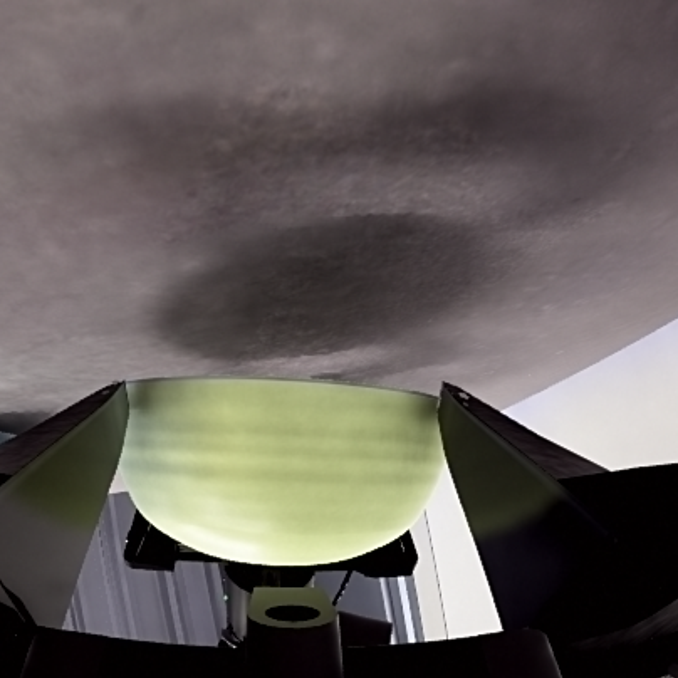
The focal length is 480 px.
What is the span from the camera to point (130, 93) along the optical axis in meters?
0.082

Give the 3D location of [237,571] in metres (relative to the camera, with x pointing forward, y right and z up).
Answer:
(0.259, -0.058, -0.138)

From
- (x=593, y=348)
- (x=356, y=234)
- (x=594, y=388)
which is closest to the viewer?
(x=356, y=234)

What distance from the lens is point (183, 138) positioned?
99 millimetres

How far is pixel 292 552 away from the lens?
0.431 feet

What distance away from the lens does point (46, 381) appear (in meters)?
0.214

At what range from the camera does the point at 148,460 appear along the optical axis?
12.9 cm

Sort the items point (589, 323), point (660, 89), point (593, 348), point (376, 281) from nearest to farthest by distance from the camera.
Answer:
1. point (660, 89)
2. point (376, 281)
3. point (589, 323)
4. point (593, 348)

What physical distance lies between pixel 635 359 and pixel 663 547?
1.699 ft

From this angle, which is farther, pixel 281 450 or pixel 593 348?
pixel 593 348

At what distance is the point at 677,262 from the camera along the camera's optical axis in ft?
0.824

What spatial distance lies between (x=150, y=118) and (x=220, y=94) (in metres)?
0.016

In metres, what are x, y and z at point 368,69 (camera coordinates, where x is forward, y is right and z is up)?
(0.093, 0.008, 0.057)

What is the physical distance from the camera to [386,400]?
0.129 meters

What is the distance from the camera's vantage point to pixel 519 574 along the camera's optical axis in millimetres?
94

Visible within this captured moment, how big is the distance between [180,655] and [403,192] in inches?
5.12

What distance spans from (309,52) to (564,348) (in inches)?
15.66

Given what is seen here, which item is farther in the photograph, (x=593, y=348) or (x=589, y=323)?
(x=593, y=348)

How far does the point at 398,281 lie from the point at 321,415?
0.317 ft

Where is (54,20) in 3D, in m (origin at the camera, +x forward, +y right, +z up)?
(0.060, -0.046, 0.056)

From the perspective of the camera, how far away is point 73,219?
112 mm

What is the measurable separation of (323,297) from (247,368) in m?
0.089

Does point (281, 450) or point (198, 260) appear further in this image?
point (198, 260)
